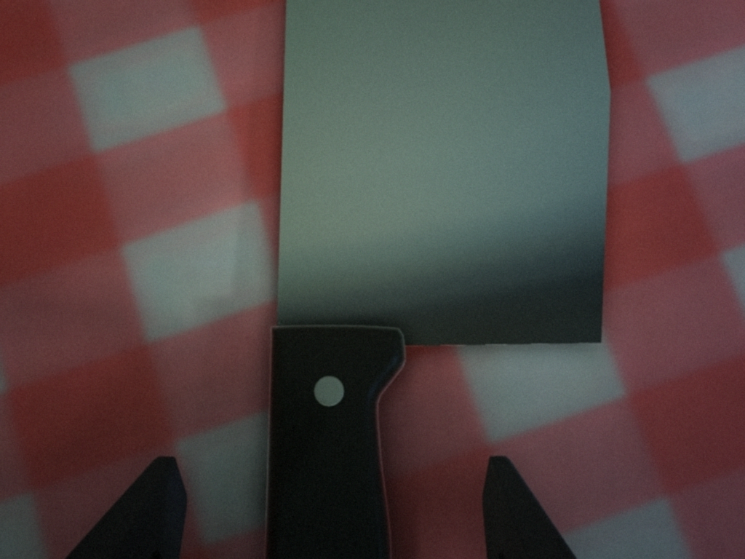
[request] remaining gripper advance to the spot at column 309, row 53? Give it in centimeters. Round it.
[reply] 10
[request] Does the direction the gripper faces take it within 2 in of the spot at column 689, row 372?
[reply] No.
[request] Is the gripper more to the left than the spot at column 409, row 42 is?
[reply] Yes.
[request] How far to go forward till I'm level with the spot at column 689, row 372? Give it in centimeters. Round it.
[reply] 4
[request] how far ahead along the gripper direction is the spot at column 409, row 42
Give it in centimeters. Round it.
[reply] 10
